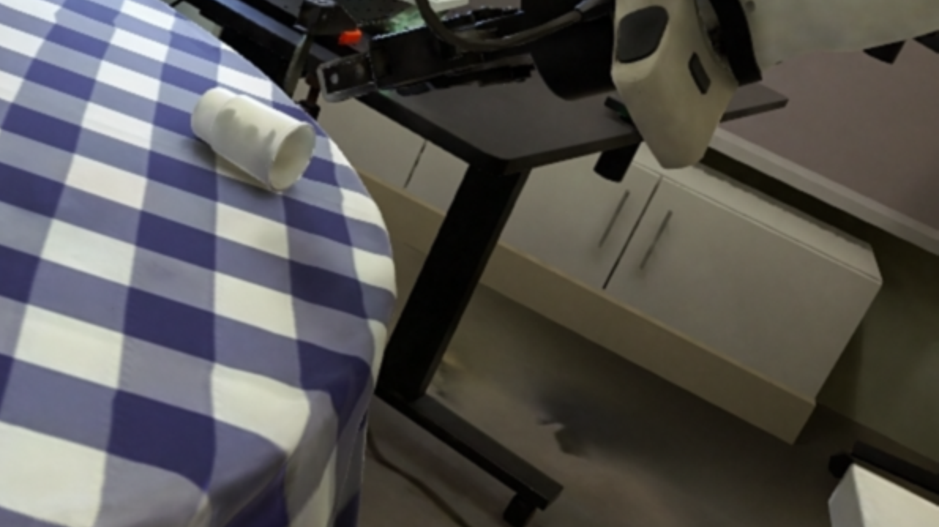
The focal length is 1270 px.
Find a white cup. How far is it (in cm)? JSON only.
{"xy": [265, 141], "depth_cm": 73.6}
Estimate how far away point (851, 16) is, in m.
0.56
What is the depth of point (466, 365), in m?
2.46
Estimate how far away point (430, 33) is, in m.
0.63
